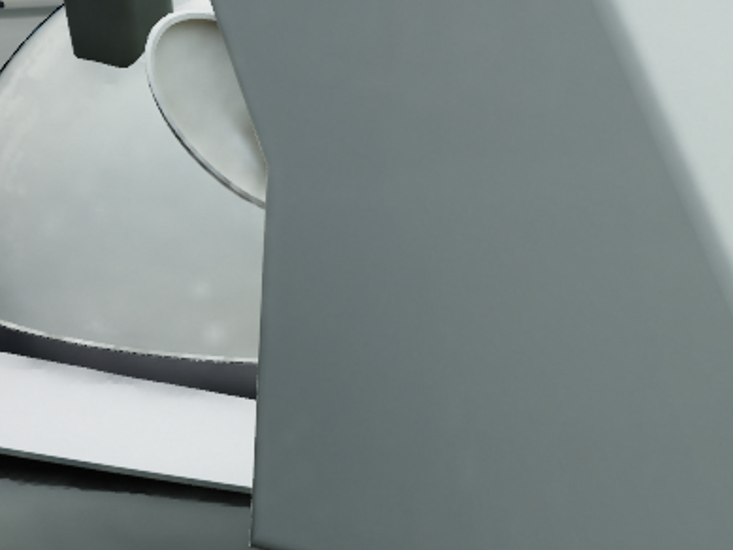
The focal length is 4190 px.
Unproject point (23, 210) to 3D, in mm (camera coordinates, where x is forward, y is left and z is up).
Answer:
(735, 60, 11)

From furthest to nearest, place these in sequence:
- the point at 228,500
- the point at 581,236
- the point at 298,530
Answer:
the point at 228,500, the point at 298,530, the point at 581,236

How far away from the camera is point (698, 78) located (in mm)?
569

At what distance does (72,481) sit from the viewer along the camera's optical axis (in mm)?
676

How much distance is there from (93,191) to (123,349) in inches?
1.11

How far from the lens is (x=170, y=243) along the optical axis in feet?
2.359

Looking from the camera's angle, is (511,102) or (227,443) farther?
(227,443)

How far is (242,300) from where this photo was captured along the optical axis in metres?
0.717

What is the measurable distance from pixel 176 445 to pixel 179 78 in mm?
83

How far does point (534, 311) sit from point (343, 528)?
0.049 metres

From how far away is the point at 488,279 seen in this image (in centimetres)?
58.2

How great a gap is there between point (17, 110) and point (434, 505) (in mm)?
180

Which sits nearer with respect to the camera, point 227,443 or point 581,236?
point 581,236

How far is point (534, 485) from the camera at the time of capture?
0.582 m

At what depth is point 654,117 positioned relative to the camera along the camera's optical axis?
0.561 metres

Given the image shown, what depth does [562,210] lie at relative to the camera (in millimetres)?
573

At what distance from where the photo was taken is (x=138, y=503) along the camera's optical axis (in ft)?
2.180

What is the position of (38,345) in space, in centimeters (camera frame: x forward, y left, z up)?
(73.3, 5.7, -1.2)

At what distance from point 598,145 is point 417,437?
5.4 cm

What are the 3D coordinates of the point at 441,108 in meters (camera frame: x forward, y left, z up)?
(0.584, -0.011, 0.023)

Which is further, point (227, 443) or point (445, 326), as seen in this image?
point (227, 443)

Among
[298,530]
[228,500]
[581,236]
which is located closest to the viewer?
[581,236]

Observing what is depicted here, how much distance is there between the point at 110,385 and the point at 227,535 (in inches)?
2.99
